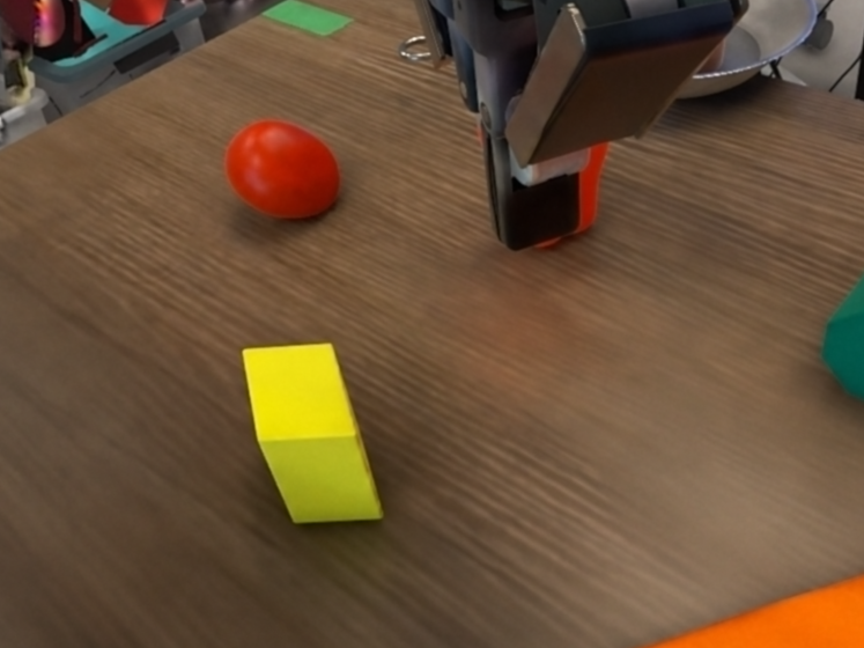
Q1. The red toy fruit @ column 290, row 162 to the yellow block @ column 317, row 457, how far? A rough figure will do.
A1. approximately 16 cm

Q2. What is the maximum extent of the yellow block @ column 317, row 457? A rough figure will do.
A2. approximately 5 cm

Q3. Could you tell me whether the yellow block @ column 317, row 457 would fit into a gap 5 cm wide?
A3. yes

Q4. the red toy fruit how wide
A rough figure will do.
A4. approximately 5 cm

